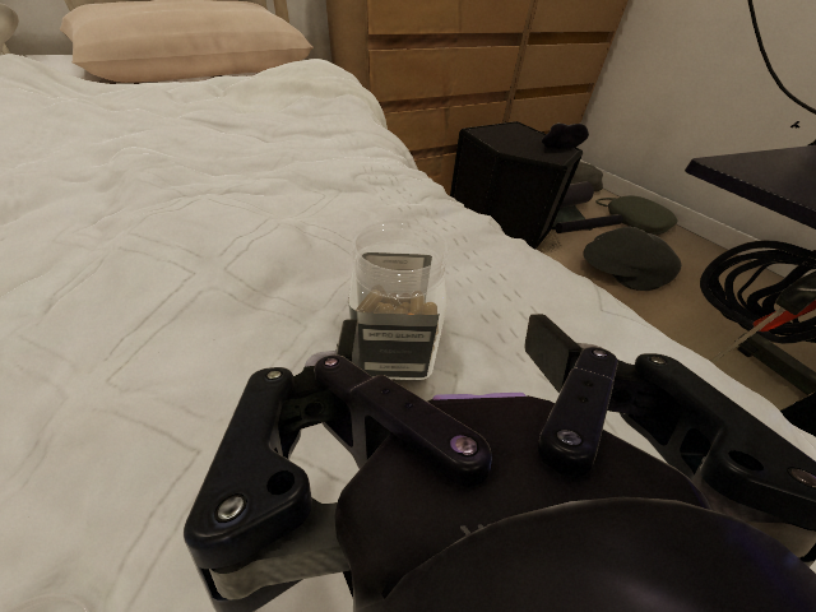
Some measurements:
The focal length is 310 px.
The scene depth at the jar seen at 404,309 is 7.8 inches.
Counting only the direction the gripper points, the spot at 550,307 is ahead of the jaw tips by 4.0 inches.
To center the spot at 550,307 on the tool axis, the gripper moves 4.8 inches right and 1.5 inches down.
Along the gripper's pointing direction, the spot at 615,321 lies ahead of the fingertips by 3.1 inches.
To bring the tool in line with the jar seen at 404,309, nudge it left.
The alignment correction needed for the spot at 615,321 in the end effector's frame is 6.7 inches right and 1.7 inches down.
